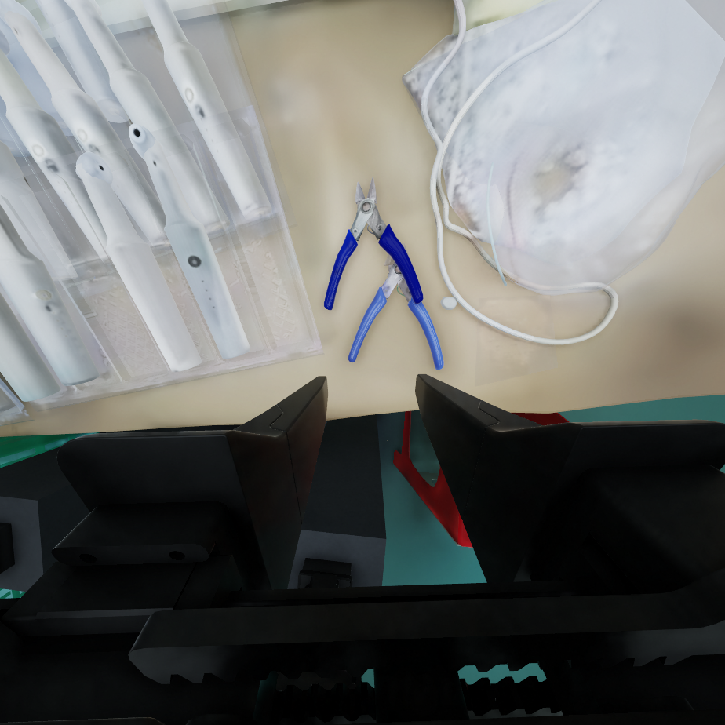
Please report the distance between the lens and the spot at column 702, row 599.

2.8 centimeters

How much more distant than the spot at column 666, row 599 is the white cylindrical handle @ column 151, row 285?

19.1 centimeters

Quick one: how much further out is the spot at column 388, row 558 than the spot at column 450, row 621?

109.5 centimeters

